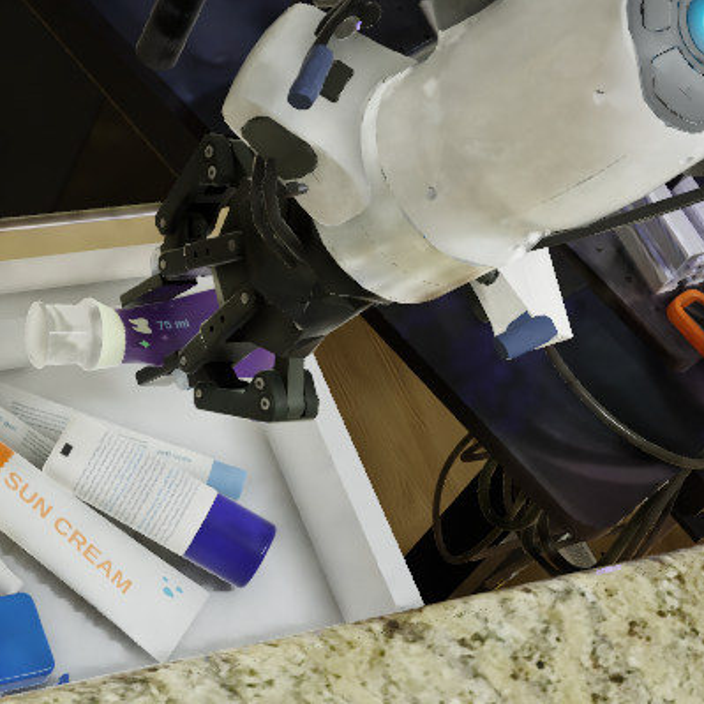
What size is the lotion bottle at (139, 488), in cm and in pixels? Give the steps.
Real span ≈ 11.8 cm
Edge pixels: (58, 442), (262, 559)
Span in pixels = √((262 - 58)² + (559 - 442)²) = 235 px
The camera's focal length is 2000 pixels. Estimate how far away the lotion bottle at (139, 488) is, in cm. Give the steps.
Distance from the camera = focal length × real span / span in pixels = 2000 × 11.8 / 235 = 100.4 cm
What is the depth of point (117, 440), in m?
1.01
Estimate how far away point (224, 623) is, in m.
1.01
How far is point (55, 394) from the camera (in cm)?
105.5
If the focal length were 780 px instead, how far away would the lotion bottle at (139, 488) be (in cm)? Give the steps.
Distance from the camera = focal length × real span / span in pixels = 780 × 11.8 / 235 = 39.2 cm
